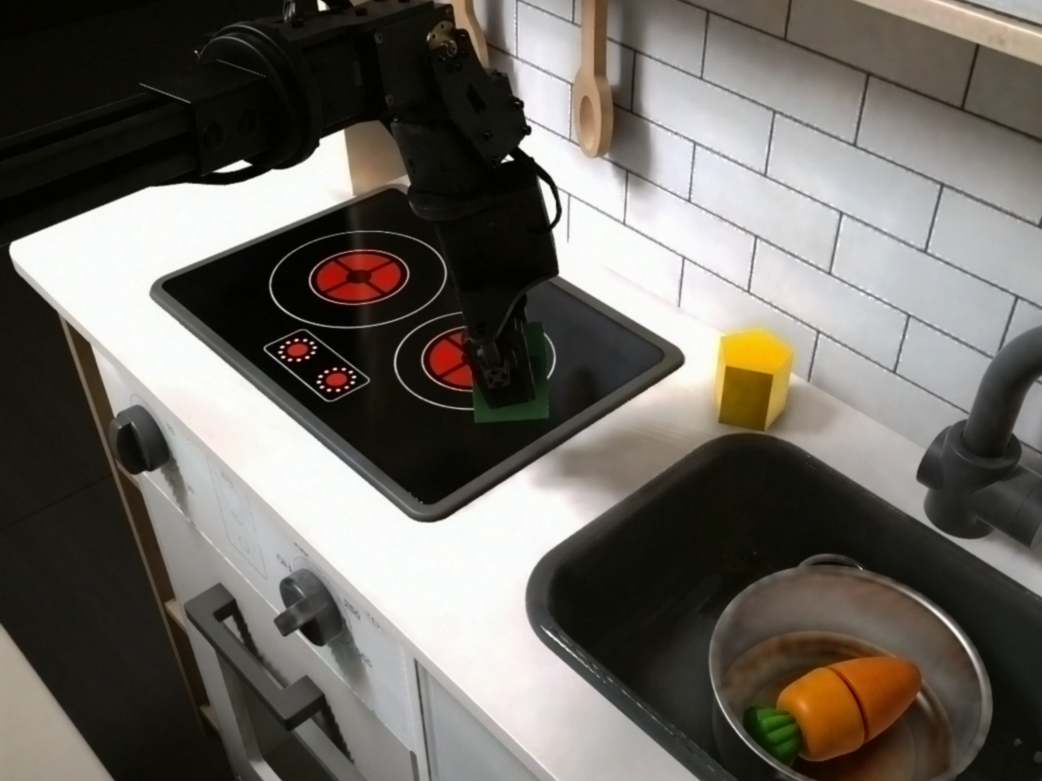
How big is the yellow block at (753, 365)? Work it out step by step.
Real span ≈ 5.4 cm
Opposite edges: (742, 427), (760, 328)
Span in pixels = sqrt((760 - 742)^2 + (427 - 328)^2) = 101 px
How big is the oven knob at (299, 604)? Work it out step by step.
Real span ≈ 4.0 cm
Opposite edges: (283, 578), (325, 644)
Span in pixels = sqrt((325 - 283)^2 + (644 - 578)^2) = 78 px
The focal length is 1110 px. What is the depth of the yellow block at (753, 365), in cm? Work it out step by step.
Distance from the camera = focal length * real span / span in pixels = 1110 * 5.4 / 101 = 59.3 cm
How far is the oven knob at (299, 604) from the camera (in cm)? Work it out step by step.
Distance from the camera = focal length * real span / span in pixels = 1110 * 4.0 / 78 = 56.9 cm
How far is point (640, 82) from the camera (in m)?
0.623
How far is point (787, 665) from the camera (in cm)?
55.0
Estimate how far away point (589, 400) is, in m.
0.606
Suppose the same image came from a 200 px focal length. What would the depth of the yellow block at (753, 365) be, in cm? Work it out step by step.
Distance from the camera = focal length * real span / span in pixels = 200 * 5.4 / 101 = 10.7 cm
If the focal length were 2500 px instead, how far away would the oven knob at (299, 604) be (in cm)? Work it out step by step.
Distance from the camera = focal length * real span / span in pixels = 2500 * 4.0 / 78 = 128.2 cm
